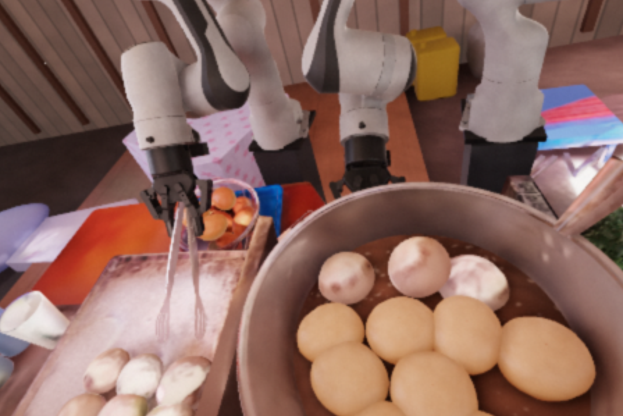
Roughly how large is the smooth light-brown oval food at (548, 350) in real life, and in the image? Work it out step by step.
Real size ≈ 7.1 cm
Opposite edges: (540, 400), (553, 321)
Size in the image = sqrt((553 - 540)^2 + (400 - 321)^2) = 80 px
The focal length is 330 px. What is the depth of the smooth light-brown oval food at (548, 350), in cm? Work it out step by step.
Depth = focal length * real size / size in the image = 330 * 7.1 / 80 = 29.3 cm
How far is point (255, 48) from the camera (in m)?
0.753
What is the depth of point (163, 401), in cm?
47.5
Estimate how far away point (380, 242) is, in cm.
46.2
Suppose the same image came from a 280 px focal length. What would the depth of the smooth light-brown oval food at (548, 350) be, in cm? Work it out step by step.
Depth = focal length * real size / size in the image = 280 * 7.1 / 80 = 24.9 cm
